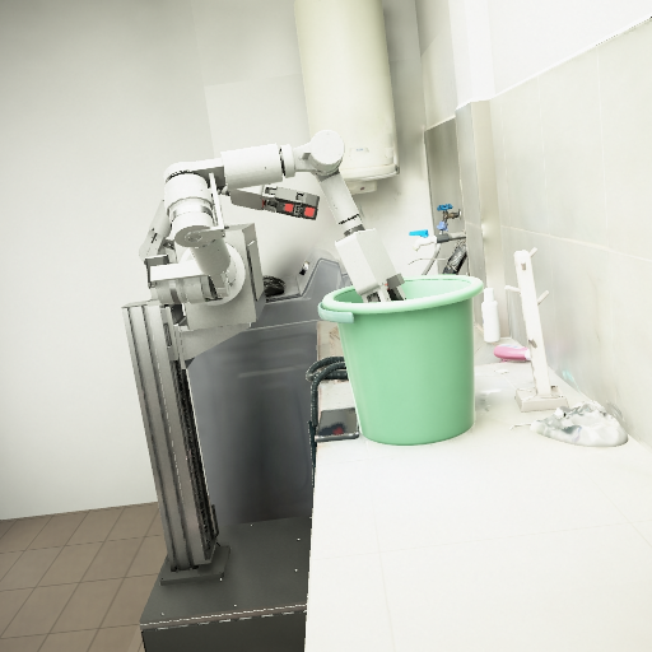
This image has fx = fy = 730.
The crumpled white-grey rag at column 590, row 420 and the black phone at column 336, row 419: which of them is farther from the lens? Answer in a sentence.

In terms of distance to the camera, between the crumpled white-grey rag at column 590, row 420 and the black phone at column 336, row 419 the larger belongs to the black phone.

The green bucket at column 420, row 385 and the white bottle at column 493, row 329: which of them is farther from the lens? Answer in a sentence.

In terms of distance to the camera, between the green bucket at column 420, row 385 and the white bottle at column 493, row 329 the larger belongs to the white bottle.

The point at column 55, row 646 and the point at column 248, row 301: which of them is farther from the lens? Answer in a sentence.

In terms of distance to the camera, between the point at column 55, row 646 and the point at column 248, row 301 the larger belongs to the point at column 55, row 646.

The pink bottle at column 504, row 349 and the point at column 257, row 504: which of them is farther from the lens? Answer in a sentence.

In terms of distance to the camera, between the pink bottle at column 504, row 349 and the point at column 257, row 504 the larger belongs to the point at column 257, row 504.

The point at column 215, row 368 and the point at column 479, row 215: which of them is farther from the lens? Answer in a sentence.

In terms of distance to the camera, between the point at column 215, row 368 and the point at column 479, row 215 the larger belongs to the point at column 215, row 368.

